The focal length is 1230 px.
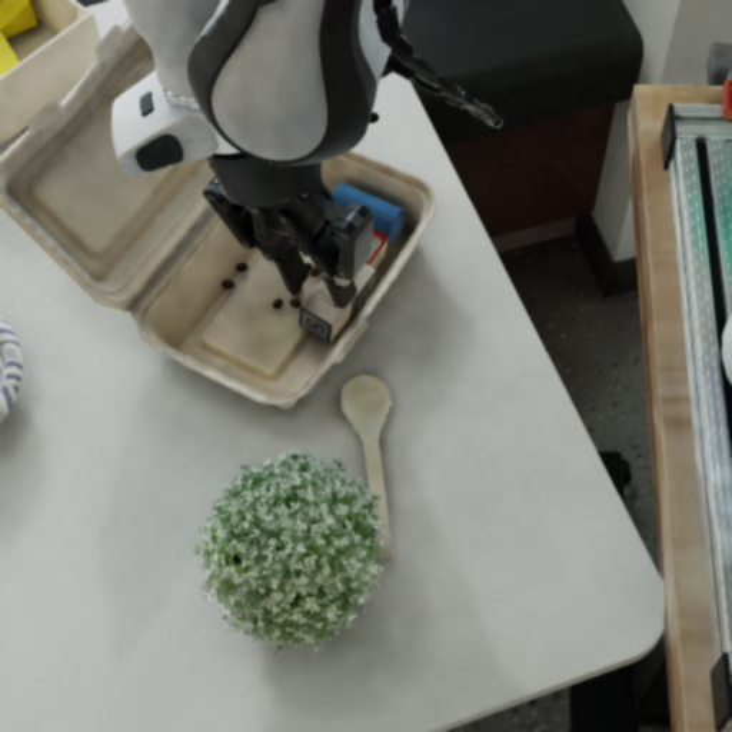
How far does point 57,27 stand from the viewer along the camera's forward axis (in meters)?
1.15

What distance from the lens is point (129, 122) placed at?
0.79 m

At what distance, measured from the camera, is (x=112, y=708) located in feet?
2.71

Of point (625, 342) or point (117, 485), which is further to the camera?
point (625, 342)

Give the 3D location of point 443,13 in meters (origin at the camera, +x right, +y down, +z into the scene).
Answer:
(0.096, -0.436, 1.519)

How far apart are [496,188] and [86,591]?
1008 millimetres

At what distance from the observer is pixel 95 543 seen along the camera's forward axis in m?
0.89

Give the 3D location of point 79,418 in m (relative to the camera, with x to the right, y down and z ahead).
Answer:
(-0.220, 0.040, 0.945)

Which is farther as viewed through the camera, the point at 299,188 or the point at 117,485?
the point at 117,485

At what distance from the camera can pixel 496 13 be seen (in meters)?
1.52

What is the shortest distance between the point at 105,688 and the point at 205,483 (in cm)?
16.3

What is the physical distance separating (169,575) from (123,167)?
0.953ft

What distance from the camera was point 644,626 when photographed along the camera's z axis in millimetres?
842

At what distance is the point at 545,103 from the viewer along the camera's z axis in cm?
152.0

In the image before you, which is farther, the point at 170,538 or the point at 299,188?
the point at 170,538

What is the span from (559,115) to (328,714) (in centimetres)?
95.0

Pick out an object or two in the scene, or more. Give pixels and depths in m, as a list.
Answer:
- green potted plant [296, 509]: 0.768 m

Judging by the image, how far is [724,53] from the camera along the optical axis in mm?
1145
